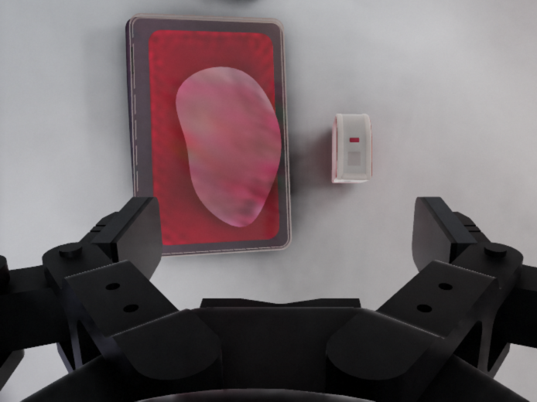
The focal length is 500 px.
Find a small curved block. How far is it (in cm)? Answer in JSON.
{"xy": [345, 131], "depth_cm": 22.6}
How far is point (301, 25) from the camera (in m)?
0.289
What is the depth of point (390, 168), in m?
0.298
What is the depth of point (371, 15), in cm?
29.8
